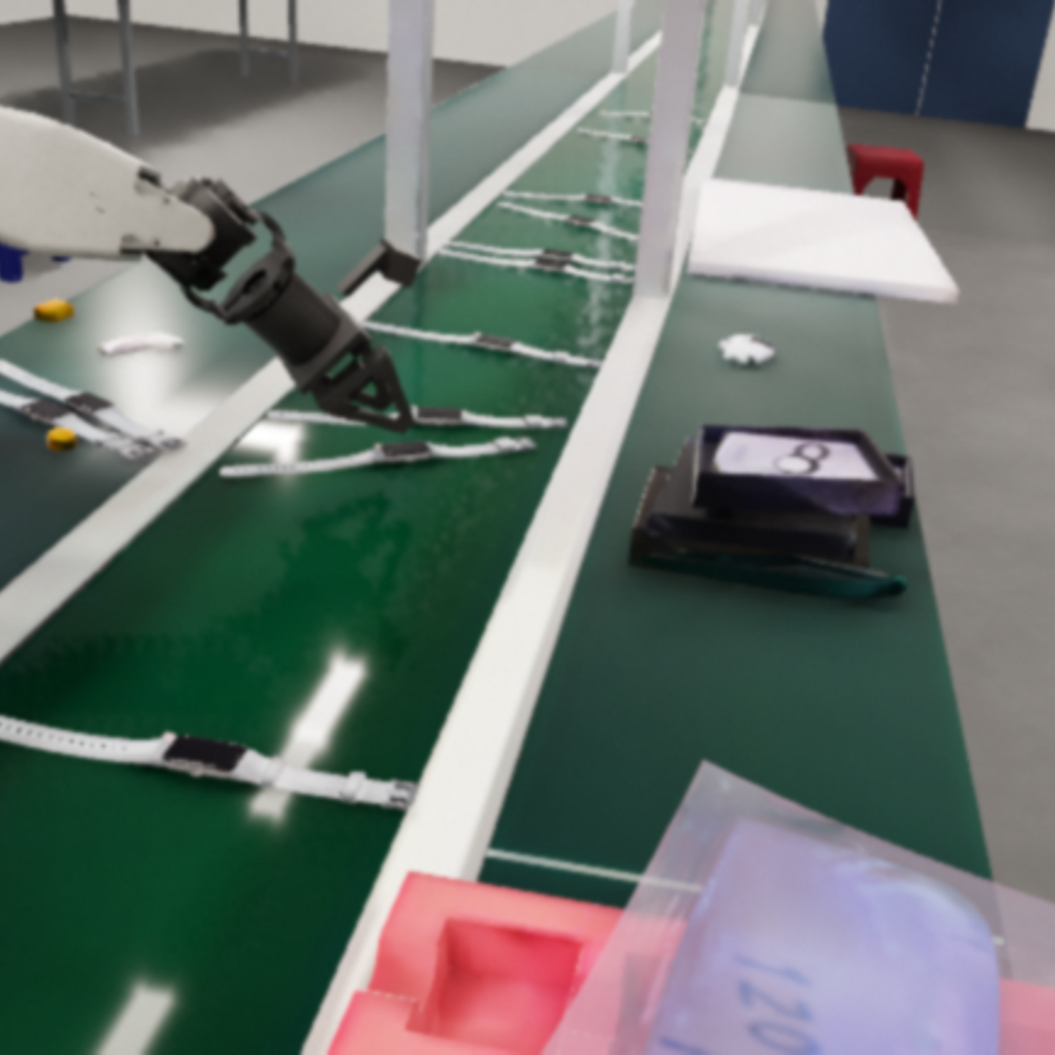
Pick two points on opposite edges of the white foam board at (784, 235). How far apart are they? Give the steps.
Physical size ~ 36.1 cm
Edge pixels: (694, 224), (937, 254)
Size in the image = sqrt((937 - 694)**2 + (254 - 224)**2) = 245 px
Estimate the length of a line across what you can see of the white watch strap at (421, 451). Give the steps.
Physical size ~ 27.1 cm
Edge pixels: (220, 472), (531, 441)
Size in the image = sqrt((531 - 220)**2 + (472 - 441)**2) = 313 px
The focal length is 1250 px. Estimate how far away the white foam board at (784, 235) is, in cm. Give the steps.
Depth = focal length * physical size / size in the image = 1250 * 36.1 / 245 = 184.2 cm
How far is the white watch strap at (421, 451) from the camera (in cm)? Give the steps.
Depth = focal length * physical size / size in the image = 1250 * 27.1 / 313 = 108.2 cm
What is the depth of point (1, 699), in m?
0.729
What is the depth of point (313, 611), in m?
0.847
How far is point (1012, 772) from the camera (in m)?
2.104
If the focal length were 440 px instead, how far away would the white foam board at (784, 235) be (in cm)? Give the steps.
Depth = focal length * physical size / size in the image = 440 * 36.1 / 245 = 64.8 cm
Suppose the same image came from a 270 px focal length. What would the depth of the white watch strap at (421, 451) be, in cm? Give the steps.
Depth = focal length * physical size / size in the image = 270 * 27.1 / 313 = 23.4 cm
